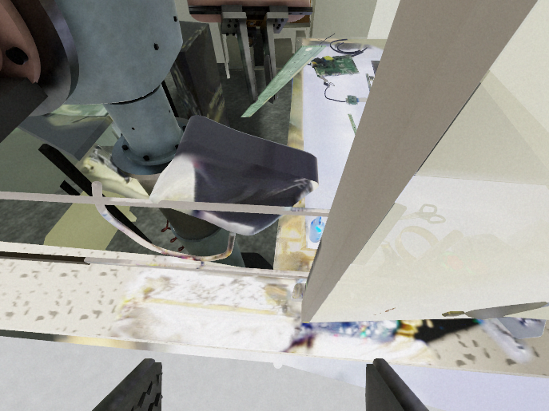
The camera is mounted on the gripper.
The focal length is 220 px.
Kindly provide the distance between the green circuit board strip seen at (295, 62) and the point at (40, 46).
Answer: Roughly 19.9 centimetres.
So how far away from us is the green circuit board strip seen at (295, 62) in this picture?
Answer: Its depth is about 19.0 centimetres.
I'd like to know how much farther the point at (96, 70) is than the point at (69, 18) from where the camera is.
Answer: The gap is 4.2 centimetres.
Camera distance of the point at (285, 17)?
Answer: It's about 27.8 centimetres away.
Which one is farther, camera-wise: the point at (241, 41) or the point at (185, 227)?
Answer: The point at (185, 227), it's more distant.
